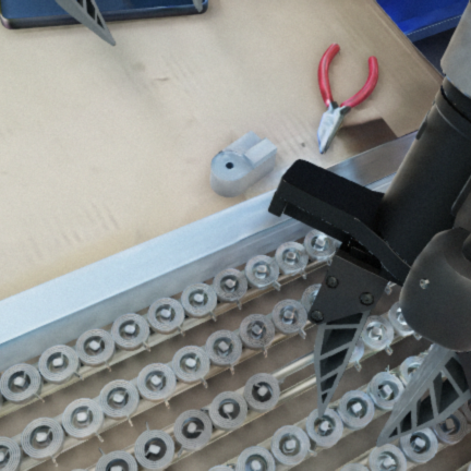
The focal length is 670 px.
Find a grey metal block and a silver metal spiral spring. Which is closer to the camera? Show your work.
Grey metal block: pixel (239, 177), depth ≈ 46.3 cm
Silver metal spiral spring: pixel (59, 366), depth ≈ 37.7 cm
Depths: 37.7 < 46.3
Answer: silver metal spiral spring
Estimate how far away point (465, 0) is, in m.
0.97
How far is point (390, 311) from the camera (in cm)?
42.2
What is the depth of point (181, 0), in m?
0.56
